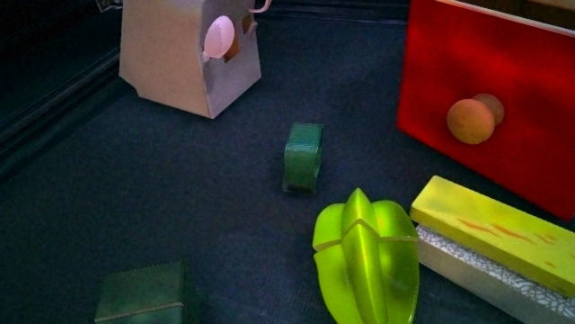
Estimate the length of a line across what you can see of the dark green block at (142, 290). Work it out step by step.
Real size ~ 4.5 cm
Opposite edges: (100, 290), (199, 292)
Size in the image = sqrt((199 - 100)**2 + (292 - 290)**2) = 99 px
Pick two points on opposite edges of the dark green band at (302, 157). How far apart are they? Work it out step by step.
Real size ~ 4.5 cm
Opposite edges: (298, 192), (306, 123)
Size in the image = sqrt((306 - 298)**2 + (192 - 123)**2) = 69 px
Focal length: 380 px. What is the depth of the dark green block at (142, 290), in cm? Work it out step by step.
Distance from the camera = focal length * real size / size in the image = 380 * 4.5 / 99 = 17.3 cm
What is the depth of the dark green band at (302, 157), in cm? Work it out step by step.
Distance from the camera = focal length * real size / size in the image = 380 * 4.5 / 69 = 24.8 cm
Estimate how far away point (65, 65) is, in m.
0.44
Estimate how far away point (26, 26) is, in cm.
48.8
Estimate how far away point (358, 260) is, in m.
0.16
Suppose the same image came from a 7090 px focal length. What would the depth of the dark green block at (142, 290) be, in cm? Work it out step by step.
Distance from the camera = focal length * real size / size in the image = 7090 * 4.5 / 99 = 322.3 cm
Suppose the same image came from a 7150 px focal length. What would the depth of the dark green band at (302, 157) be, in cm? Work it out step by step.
Distance from the camera = focal length * real size / size in the image = 7150 * 4.5 / 69 = 466.3 cm
